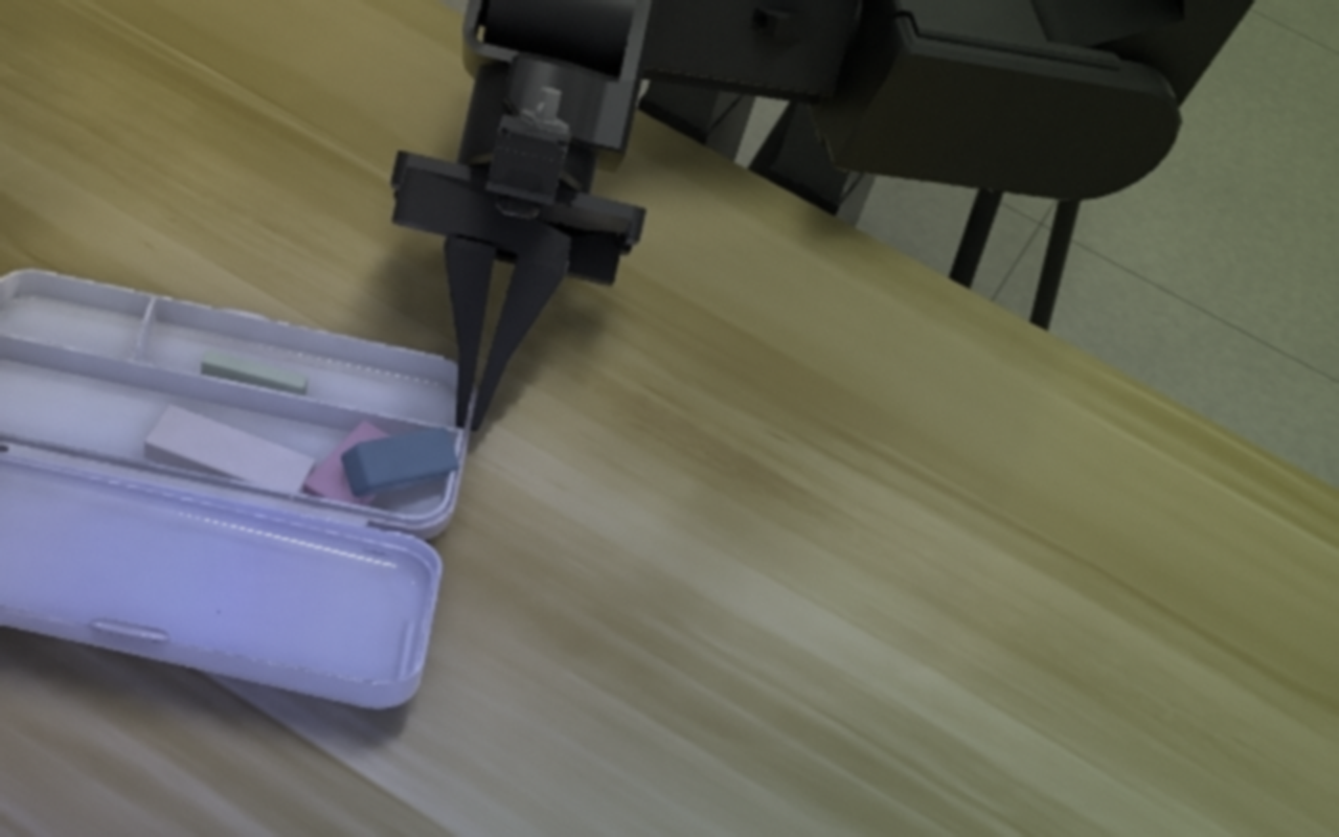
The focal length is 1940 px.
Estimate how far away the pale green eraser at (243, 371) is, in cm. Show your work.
Real size: about 4.3 cm
Edges: (203, 361), (307, 388)
Size in pixels = sqrt((307 - 203)^2 + (388 - 361)^2) = 107 px
Depth = focal length * real size / size in pixels = 1940 * 4.3 / 107 = 78.0 cm
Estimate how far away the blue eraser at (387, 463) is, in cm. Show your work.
Real size: about 4.5 cm
Edges: (345, 472), (453, 451)
Size in pixels = sqrt((453 - 345)^2 + (472 - 451)^2) = 110 px
Depth = focal length * real size / size in pixels = 1940 * 4.5 / 110 = 79.4 cm
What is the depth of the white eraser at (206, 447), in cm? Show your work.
Real size: about 6.3 cm
Edges: (152, 430), (305, 480)
Size in pixels = sqrt((305 - 152)^2 + (480 - 430)^2) = 161 px
Depth = focal length * real size / size in pixels = 1940 * 6.3 / 161 = 75.9 cm
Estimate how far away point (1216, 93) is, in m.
2.40
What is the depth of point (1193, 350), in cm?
207.9
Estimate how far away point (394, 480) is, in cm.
75.8
